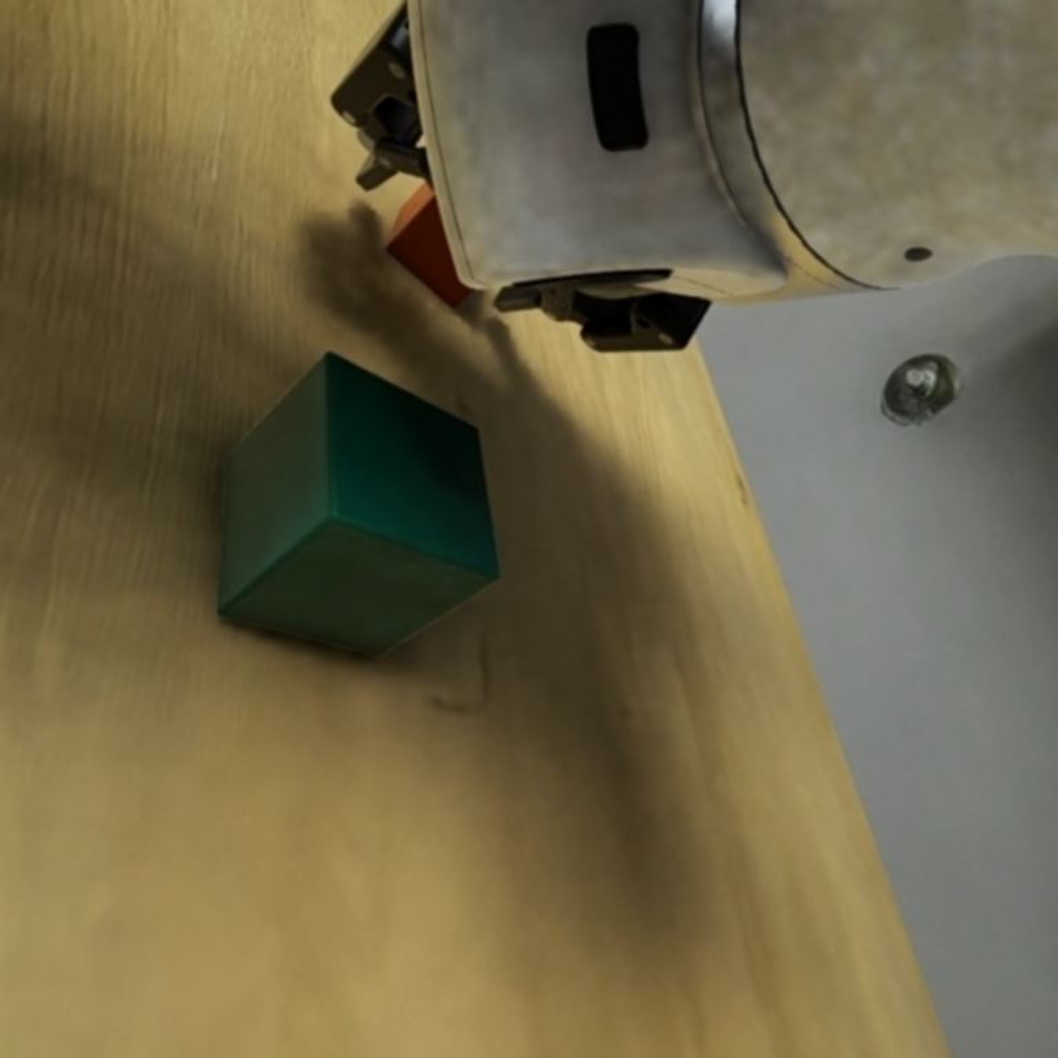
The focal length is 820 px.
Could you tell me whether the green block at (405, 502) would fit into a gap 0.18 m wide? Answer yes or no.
Yes

